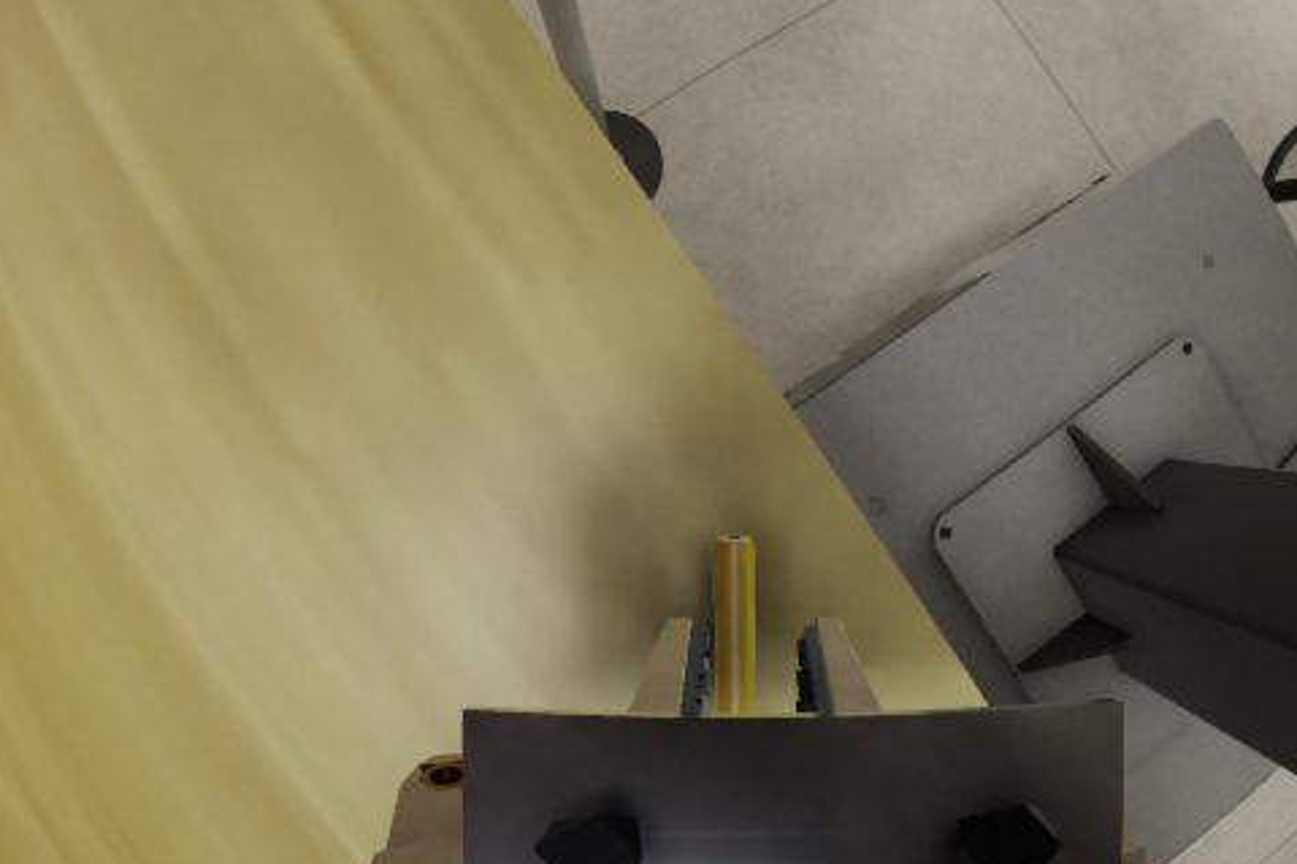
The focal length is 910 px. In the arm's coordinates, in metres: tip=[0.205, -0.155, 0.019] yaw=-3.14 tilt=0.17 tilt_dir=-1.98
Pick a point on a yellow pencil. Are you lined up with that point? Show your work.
Yellow pencil: at (737, 551)
Spot straight below the gripper: (746, 657)
Gap right in the image ≈ -0.002 m
Gap up in the image ≈ 0.020 m
Image right, in the arm's axes = (cos(yaw), sin(yaw)) = (cos(-3.14), sin(-3.14)) = (-1.000, -0.002)
Image up, in the arm's axes = (-sin(yaw), cos(yaw)) = (0.002, -1.000)
Move = gap right × image right + gap up × image up = -0.002 × (-1.000, -0.002) + 0.020 × (0.002, -1.000) = (0.002, -0.020) m
New position = tip + move = (0.205, -0.155) + (0.002, -0.020) = (0.207, -0.175) m
Length of the move = √(0.002² + (-0.020)²) = 0.02010 m
Lined up (within 0.02 m)? 0.02010 ≥ 0.02, so no
